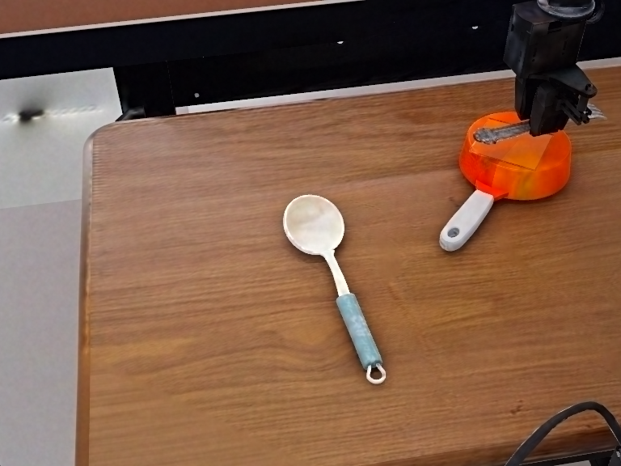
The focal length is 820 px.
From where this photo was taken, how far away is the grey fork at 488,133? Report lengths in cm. Approximately 64.3 centimetres.
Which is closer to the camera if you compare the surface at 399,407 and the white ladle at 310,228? The surface at 399,407.
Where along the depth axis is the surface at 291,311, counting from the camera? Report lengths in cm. Approximately 58.5 centimetres.
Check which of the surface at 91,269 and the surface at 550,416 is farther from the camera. The surface at 91,269.
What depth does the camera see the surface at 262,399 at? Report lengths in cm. Approximately 53.1 centimetres.
